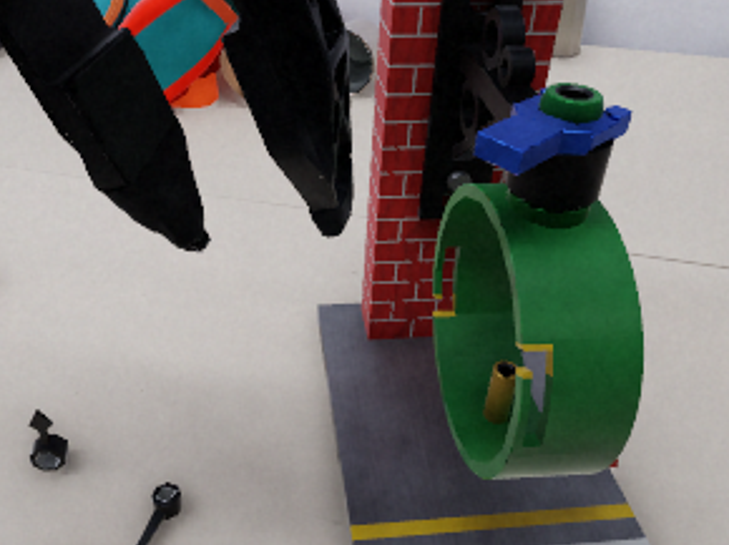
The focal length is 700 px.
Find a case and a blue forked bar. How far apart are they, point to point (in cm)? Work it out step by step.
Case: at (594, 330), depth ≈ 18.7 cm
Blue forked bar: at (493, 144), depth ≈ 17.5 cm
Difference across the image ≈ 5.7 cm
Depth difference = 18.7 - 17.5 = 1.2 cm
Straight-line distance = sqrt(difference across the image^2 + depth difference^2) = sqrt(5.7^2 + 1.2^2) = 5.8 cm
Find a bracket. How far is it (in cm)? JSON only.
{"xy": [471, 84], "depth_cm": 25.7}
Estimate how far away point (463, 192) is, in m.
0.235
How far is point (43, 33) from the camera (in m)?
0.141
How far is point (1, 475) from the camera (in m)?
0.297
